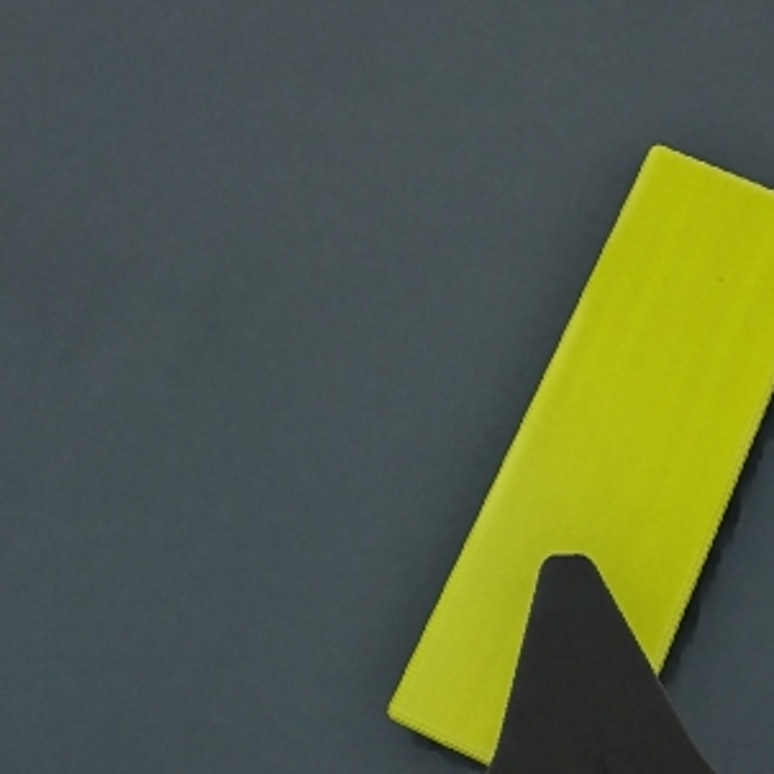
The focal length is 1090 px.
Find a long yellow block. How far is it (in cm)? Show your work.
Location: (685, 298)
Edge pixels: (520, 424), (722, 519)
Size in the image = √((722 - 520)² + (519 - 424)²) = 223 px
Actual size ≈ 3.0 cm
Distance = focal length × actual size / size in the image = 1090 × 3.0 / 223 = 14.7 cm
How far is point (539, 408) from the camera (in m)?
0.151
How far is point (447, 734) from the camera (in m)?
0.139
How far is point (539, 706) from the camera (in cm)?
8.7
